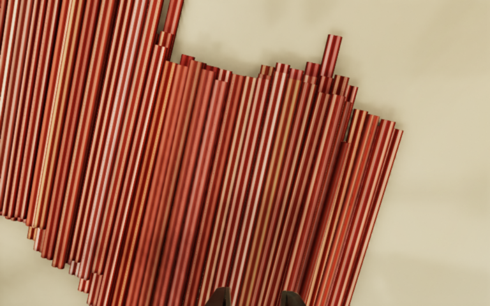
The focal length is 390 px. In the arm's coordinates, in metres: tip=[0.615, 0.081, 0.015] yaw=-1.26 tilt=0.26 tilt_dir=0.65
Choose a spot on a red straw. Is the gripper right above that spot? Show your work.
Red straw: pixel (332, 183)
Spot straight below the gripper: (270, 218)
Offset right in the picture ≈ 0.025 m
Offset up in the picture ≈ 0.016 m
Picture right, in the arm's axes = (cos(yaw), sin(yaw)) = (cos(-1.26), sin(-1.26)) = (0.306, -0.952)
Picture up, in the arm's axes = (-sin(yaw), cos(yaw)) = (0.952, 0.306)
Move = offset right × picture right + offset up × picture up = 0.025 × (0.306, -0.952) + 0.016 × (0.952, 0.306) = (0.023, -0.019) m
Target = tip + move = (0.615, 0.081) + (0.023, -0.019) = (0.638, 0.062) m
Length of the move = √(0.023² + (-0.019)²) = 0.030 m
Lined up (within 0.02 m)? 0.030 ≥ 0.02, so no
